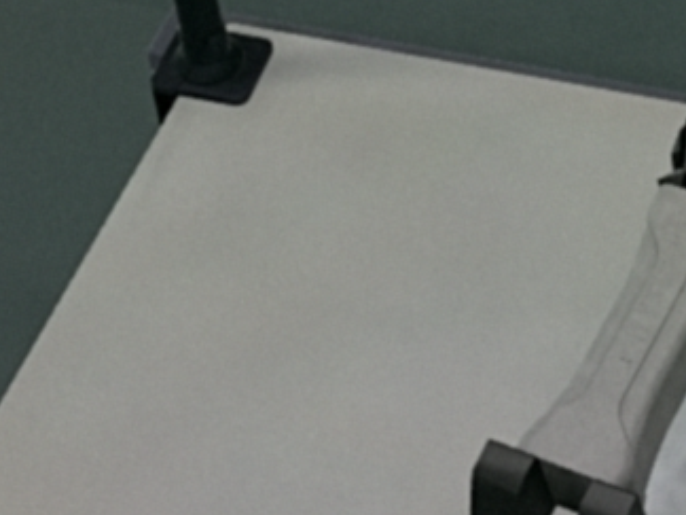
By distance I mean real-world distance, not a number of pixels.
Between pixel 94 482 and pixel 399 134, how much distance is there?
395 millimetres

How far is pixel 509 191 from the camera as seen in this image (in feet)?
8.037

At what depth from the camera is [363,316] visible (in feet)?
7.807

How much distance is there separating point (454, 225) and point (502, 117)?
0.120 meters

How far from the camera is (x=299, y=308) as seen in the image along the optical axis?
239.4 cm

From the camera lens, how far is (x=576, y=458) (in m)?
1.683

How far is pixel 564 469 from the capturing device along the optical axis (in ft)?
5.530

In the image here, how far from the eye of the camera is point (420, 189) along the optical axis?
2463 millimetres

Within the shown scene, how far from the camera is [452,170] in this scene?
2473 millimetres

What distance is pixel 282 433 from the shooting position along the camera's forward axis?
231.2 centimetres

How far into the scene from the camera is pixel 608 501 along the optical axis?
5.453 feet

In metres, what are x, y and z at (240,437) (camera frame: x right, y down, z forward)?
(-0.073, 0.129, 2.314)

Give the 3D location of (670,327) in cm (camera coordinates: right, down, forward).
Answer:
(17.5, 3.7, 171.4)

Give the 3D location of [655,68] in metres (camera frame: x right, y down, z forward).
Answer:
(0.352, -0.213, 3.614)
